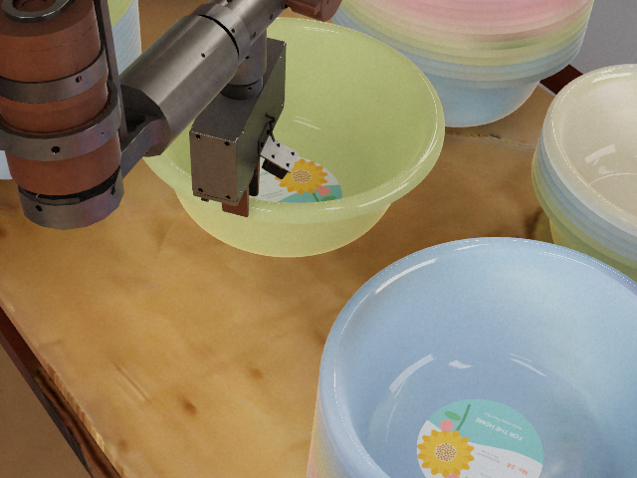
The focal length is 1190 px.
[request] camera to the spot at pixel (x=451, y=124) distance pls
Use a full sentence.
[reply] The depth of the spot at pixel (x=451, y=124) is 165.2 centimeters.
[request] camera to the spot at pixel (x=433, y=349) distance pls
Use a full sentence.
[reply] The depth of the spot at pixel (x=433, y=349) is 115.4 centimeters.
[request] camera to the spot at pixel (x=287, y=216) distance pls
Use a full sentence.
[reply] The depth of the spot at pixel (x=287, y=216) is 118.6 centimeters.
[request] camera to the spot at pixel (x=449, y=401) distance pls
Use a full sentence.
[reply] The depth of the spot at pixel (x=449, y=401) is 113.8 centimeters.
